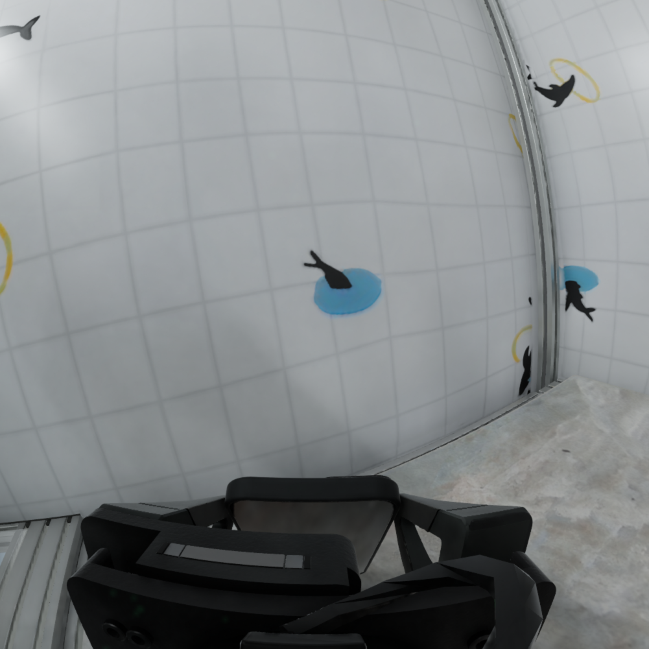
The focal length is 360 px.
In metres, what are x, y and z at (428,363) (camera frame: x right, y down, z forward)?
(0.136, 0.051, 0.457)

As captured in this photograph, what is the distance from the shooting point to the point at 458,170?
0.441m

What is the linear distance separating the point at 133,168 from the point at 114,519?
32.3cm

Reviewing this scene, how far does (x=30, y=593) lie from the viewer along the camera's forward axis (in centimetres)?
17.5

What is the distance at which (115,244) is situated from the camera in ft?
0.962

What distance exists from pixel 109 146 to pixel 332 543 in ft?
1.204

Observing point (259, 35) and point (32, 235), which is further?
point (259, 35)

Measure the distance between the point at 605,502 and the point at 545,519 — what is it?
6.6 centimetres

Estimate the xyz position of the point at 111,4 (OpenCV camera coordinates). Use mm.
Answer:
(-235, -359, 235)

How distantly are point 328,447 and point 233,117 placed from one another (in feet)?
1.260

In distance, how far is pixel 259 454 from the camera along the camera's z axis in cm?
37.9

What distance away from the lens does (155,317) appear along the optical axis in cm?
31.8

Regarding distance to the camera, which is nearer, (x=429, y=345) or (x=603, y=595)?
(x=603, y=595)

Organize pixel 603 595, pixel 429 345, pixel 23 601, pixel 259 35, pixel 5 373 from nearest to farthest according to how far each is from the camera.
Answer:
pixel 603 595
pixel 23 601
pixel 5 373
pixel 259 35
pixel 429 345

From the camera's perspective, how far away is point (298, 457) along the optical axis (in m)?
0.399

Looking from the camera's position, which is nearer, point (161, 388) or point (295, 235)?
point (161, 388)

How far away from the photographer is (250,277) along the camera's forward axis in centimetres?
35.1

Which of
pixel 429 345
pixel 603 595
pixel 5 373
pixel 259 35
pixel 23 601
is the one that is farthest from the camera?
pixel 429 345

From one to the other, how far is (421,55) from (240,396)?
0.510 meters

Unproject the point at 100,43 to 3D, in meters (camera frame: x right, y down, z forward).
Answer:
(-0.235, -0.298, 0.244)

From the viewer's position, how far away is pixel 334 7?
33.8 cm

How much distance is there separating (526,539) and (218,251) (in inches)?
13.01

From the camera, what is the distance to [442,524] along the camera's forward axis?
0.305 ft
